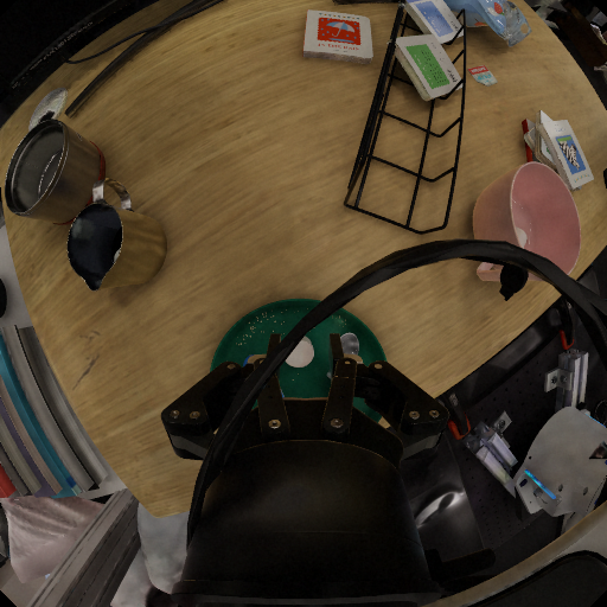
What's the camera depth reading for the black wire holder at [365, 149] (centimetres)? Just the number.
17.8
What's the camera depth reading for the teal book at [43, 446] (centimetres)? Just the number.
25.5
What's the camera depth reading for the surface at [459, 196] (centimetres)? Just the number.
29.2
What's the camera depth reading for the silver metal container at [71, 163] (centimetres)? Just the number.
20.5
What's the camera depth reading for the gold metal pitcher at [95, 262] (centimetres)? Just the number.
24.4
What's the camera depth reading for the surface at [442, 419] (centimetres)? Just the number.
11.3
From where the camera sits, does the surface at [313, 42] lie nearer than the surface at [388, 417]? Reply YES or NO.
NO
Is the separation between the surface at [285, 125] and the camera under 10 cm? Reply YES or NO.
NO
